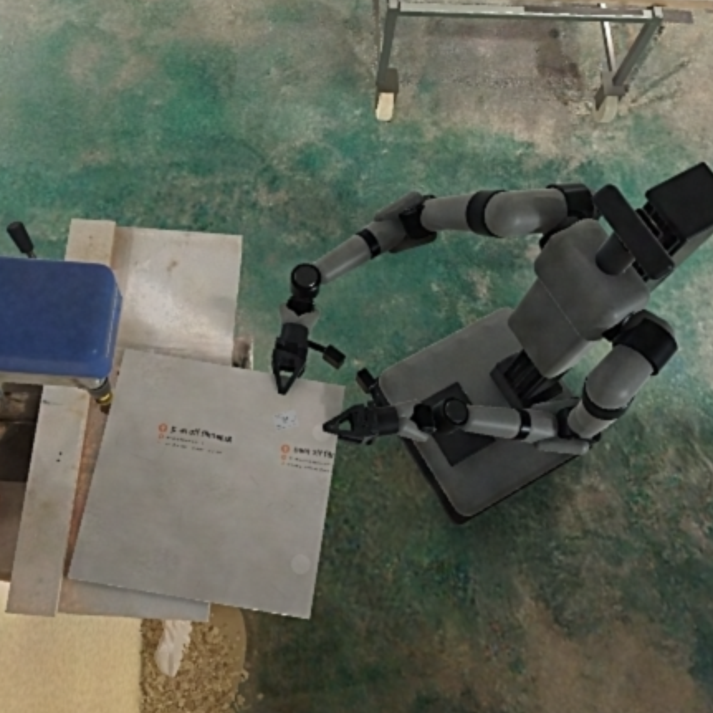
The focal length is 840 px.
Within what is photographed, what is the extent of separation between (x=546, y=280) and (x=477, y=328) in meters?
0.86

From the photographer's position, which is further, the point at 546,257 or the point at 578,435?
the point at 578,435

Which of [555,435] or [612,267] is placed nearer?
[612,267]

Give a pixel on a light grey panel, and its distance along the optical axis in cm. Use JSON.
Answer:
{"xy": [214, 483], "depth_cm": 157.2}

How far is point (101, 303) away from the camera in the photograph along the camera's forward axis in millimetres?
1178

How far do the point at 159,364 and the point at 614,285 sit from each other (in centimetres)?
86.4

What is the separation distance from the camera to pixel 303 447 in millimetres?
1617

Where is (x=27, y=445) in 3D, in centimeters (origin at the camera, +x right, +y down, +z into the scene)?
(-70.0, 19.1, 175.7)

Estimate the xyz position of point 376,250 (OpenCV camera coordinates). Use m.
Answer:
(0.041, -0.221, 1.774)

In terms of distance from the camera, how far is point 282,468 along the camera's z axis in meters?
1.60

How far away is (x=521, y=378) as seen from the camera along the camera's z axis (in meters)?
2.25

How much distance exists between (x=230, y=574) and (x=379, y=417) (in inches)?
15.99

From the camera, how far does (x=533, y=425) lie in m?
1.74

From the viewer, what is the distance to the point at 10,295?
1162 millimetres

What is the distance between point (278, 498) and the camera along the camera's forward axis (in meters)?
1.58

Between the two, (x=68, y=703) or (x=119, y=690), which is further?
(x=119, y=690)

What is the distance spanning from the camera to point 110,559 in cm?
150.3

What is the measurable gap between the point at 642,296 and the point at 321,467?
0.66 meters
